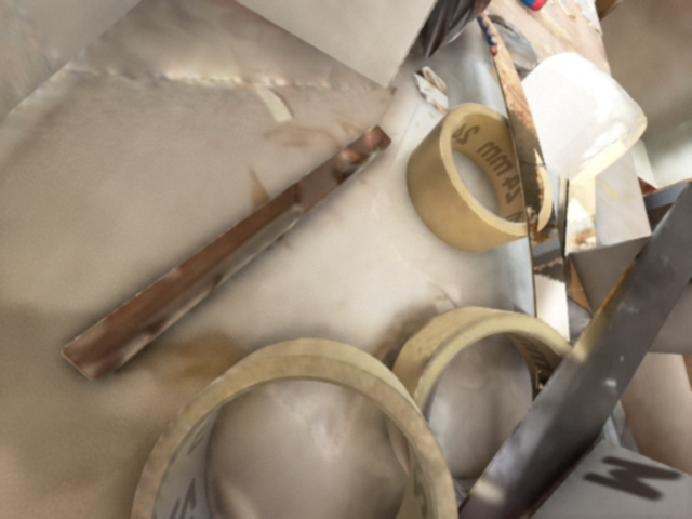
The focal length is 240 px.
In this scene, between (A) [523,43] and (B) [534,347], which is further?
(A) [523,43]

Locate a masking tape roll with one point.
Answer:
[444,340]

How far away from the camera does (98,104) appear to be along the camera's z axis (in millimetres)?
123

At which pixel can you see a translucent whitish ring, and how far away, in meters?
(567, 106), 0.230 meters

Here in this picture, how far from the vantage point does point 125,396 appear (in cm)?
9.8

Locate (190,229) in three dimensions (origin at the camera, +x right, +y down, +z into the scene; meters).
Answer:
(-0.079, -0.015, 0.122)

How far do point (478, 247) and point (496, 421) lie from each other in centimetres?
11.5

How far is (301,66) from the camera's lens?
17.7 cm

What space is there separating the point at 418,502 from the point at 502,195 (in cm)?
21.8

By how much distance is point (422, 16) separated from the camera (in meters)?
0.156

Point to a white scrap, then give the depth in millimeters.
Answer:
[433,91], 221 millimeters

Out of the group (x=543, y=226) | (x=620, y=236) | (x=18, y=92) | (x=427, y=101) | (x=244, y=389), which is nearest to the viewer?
(x=244, y=389)

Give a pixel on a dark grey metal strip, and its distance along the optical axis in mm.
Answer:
[529, 474], 104 mm

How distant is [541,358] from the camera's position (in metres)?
0.137

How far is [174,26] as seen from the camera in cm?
14.9

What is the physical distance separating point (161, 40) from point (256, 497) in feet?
0.811

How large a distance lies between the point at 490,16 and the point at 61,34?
423mm

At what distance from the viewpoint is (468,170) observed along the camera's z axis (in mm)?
213

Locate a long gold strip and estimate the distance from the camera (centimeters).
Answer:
[524, 128], 18.8 centimeters

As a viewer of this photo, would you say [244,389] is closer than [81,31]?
Yes

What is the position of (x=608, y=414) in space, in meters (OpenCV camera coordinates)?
(0.131, 0.078, 0.121)

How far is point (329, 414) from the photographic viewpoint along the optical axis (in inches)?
4.81

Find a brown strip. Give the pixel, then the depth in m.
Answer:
(140, 319), 0.097 m
